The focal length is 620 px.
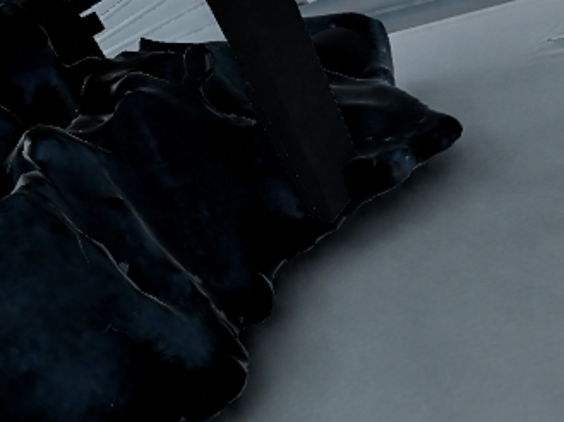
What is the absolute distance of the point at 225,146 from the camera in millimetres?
163

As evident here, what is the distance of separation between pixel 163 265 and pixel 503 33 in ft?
0.76

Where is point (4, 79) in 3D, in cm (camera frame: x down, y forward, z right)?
(-3.5, 17.3, -7.4)

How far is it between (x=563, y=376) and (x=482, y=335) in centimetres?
2.0

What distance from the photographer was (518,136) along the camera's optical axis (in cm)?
18.7

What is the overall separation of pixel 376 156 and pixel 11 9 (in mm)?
102

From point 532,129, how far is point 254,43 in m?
0.09

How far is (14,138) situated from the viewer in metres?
0.14

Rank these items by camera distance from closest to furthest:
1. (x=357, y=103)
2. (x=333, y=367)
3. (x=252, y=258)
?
1. (x=333, y=367)
2. (x=252, y=258)
3. (x=357, y=103)

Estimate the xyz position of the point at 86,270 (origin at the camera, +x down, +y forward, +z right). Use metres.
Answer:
(0.011, 0.111, -0.034)

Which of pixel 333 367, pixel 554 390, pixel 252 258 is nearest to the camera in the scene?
pixel 554 390

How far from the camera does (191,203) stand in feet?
0.50

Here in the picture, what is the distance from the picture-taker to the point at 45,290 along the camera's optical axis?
0.11 metres

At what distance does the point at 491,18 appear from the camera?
1.106 feet

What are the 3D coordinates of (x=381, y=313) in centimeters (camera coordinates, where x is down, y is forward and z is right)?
(2.3, 13.9, 2.3)

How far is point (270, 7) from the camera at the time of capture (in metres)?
0.15

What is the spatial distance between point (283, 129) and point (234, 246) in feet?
0.10

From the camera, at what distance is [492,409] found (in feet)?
0.32

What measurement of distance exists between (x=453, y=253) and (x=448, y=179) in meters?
0.04

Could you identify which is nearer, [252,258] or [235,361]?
[235,361]

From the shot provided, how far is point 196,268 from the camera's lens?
0.486ft

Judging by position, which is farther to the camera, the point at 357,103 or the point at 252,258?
the point at 357,103
